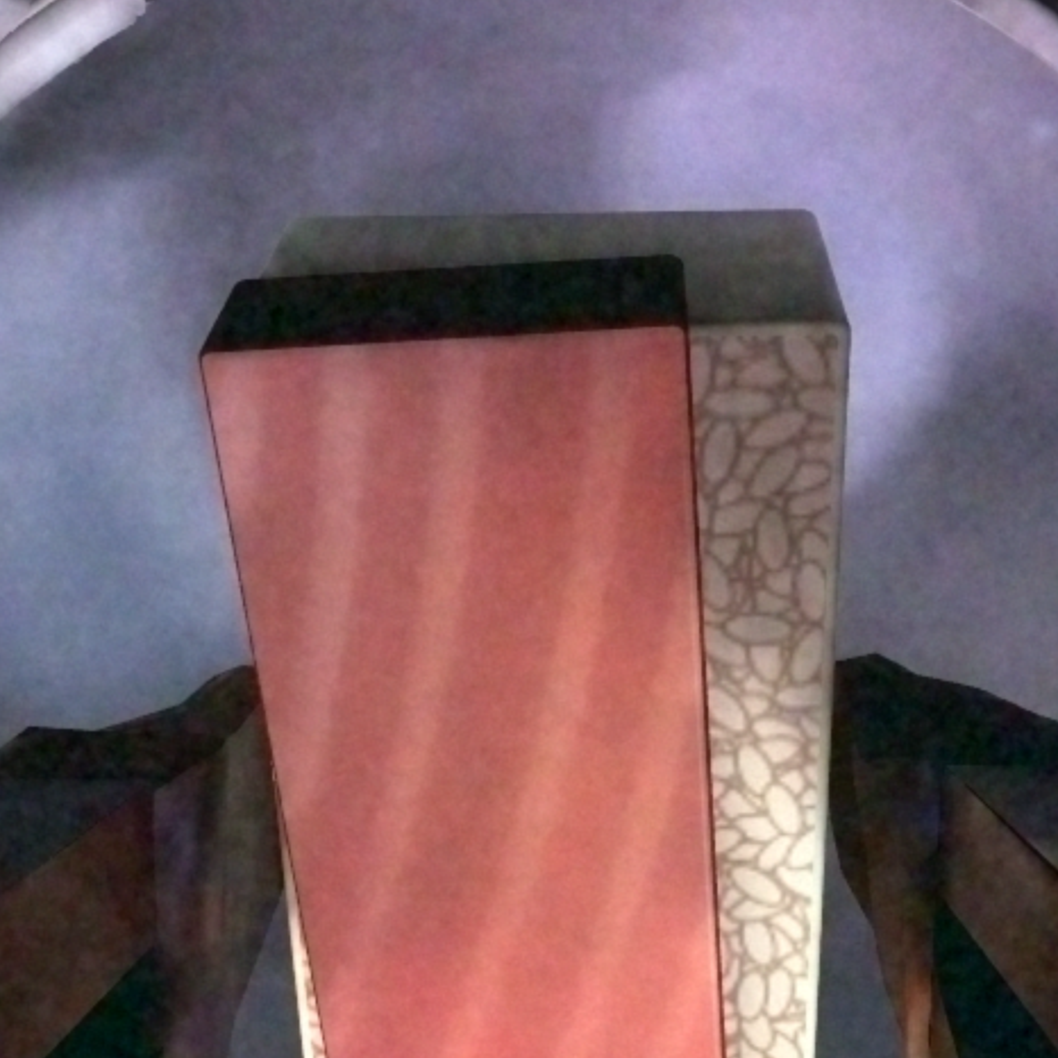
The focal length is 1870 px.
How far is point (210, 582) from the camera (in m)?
0.19
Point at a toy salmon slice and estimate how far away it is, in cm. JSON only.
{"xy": [489, 920], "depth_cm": 10.9}
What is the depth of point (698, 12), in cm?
16.4
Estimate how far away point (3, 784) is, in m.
0.10
